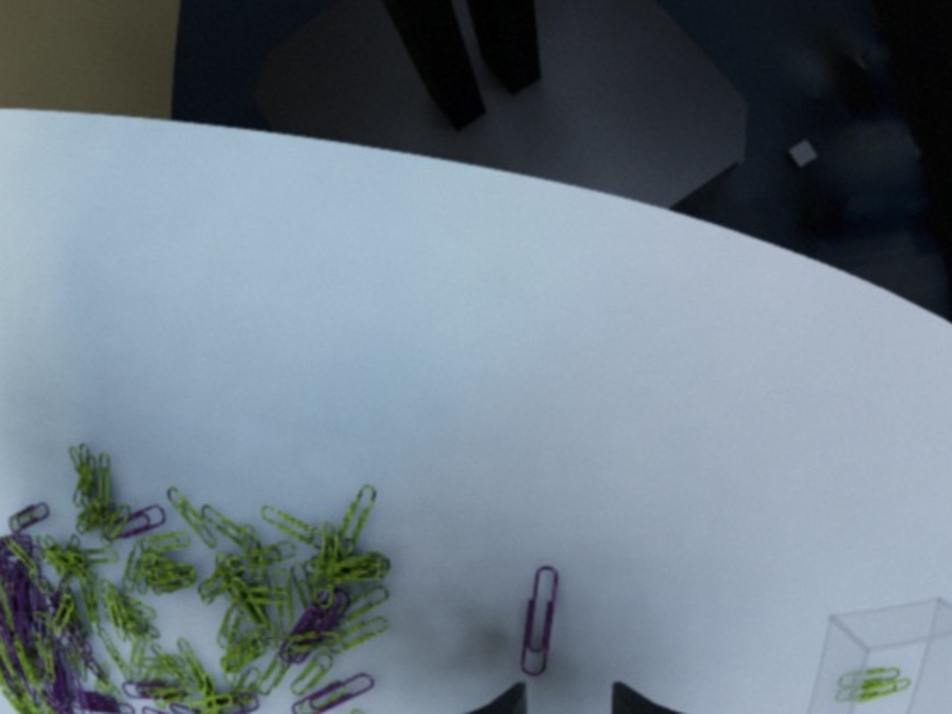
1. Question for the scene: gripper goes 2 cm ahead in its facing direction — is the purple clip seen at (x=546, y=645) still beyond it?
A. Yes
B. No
A
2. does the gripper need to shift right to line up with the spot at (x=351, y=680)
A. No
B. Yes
A
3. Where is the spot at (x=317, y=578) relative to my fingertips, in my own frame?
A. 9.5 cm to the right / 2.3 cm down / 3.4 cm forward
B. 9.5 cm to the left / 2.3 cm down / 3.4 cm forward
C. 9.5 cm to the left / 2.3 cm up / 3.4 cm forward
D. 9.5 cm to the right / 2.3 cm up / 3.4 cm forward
C
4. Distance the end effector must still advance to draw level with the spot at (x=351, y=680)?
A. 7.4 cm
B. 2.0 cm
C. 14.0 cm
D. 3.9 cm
D
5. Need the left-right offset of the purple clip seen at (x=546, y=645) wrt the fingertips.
0.8 cm to the left.
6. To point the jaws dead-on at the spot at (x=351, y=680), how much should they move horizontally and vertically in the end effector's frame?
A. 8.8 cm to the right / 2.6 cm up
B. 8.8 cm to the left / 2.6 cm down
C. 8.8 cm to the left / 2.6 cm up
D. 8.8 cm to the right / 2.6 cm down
B
